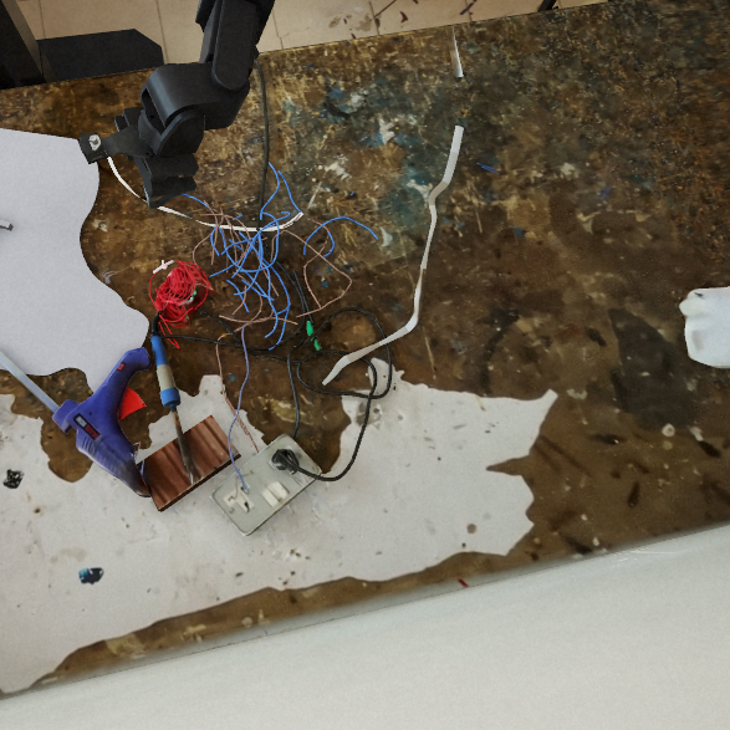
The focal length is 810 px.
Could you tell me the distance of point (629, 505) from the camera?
4.049 feet

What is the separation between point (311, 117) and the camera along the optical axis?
4.359 ft

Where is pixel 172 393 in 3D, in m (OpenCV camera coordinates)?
(-0.278, 0.041, 1.173)

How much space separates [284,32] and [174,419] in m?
1.69

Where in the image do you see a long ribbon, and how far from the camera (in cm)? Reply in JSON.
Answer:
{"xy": [338, 363], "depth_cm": 123.3}

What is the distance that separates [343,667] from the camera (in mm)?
738

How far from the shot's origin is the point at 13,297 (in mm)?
1216

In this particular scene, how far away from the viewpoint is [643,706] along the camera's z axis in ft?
1.34

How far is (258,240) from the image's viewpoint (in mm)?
1275

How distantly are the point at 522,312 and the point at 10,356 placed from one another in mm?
782

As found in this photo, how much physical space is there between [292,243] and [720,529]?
2.584 ft

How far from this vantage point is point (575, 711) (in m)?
0.43

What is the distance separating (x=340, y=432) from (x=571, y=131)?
2.126 feet

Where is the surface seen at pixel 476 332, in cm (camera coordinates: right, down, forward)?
(17.7, -5.1, 127.3)

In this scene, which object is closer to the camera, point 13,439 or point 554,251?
point 13,439

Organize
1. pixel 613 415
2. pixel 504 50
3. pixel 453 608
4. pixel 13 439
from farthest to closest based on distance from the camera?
pixel 504 50
pixel 613 415
pixel 13 439
pixel 453 608

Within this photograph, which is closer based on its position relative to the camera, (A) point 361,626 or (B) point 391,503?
(A) point 361,626

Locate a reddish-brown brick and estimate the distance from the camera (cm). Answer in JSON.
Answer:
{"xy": [205, 448], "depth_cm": 116.2}

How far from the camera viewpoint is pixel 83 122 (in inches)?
50.92
